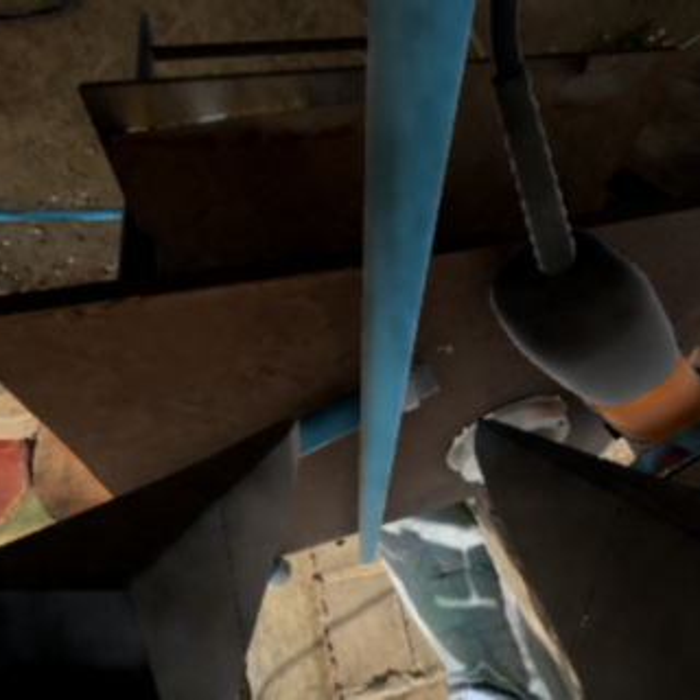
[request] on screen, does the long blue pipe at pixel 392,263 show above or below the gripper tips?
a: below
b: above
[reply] b
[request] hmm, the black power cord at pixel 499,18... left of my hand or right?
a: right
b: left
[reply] a
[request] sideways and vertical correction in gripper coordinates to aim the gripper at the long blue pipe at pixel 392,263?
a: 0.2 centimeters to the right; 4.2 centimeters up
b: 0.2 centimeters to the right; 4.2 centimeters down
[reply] a
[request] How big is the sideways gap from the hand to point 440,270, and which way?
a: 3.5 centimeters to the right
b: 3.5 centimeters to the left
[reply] a
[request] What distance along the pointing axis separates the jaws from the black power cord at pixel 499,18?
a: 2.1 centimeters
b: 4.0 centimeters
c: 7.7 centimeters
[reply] b
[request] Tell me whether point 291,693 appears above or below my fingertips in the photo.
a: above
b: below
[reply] b
